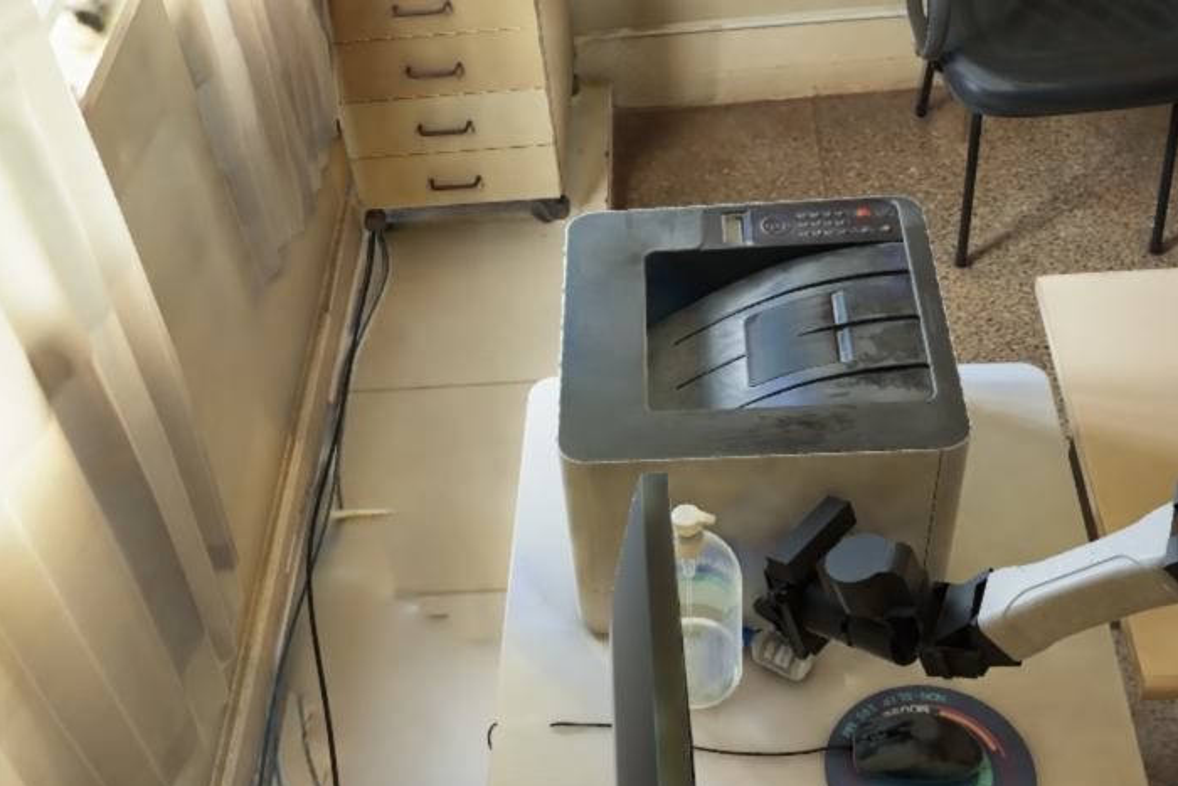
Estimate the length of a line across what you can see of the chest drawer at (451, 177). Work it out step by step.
Physical size: about 42.2 cm
Edge pixels: (355, 183), (556, 171)
Apparent size = sqrt((556 - 355)^2 + (183 - 171)^2) = 201 px
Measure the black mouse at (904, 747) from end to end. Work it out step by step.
Physical size: about 12.9 cm
Edge pixels: (841, 747), (982, 747)
Apparent size = 982 - 841 = 141 px
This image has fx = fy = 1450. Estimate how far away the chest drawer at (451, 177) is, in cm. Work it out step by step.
Depth = focal length * physical size / apparent size = 1450 * 42.2 / 201 = 304.4 cm
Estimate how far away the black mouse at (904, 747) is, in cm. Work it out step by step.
Depth = focal length * physical size / apparent size = 1450 * 12.9 / 141 = 132.7 cm
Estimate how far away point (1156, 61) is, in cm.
258.3
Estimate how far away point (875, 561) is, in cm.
122.5
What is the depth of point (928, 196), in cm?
312.8
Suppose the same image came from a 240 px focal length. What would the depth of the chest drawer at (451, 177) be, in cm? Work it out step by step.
Depth = focal length * physical size / apparent size = 240 * 42.2 / 201 = 50.4 cm
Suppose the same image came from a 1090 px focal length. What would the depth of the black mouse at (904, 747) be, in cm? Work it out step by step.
Depth = focal length * physical size / apparent size = 1090 * 12.9 / 141 = 99.7 cm
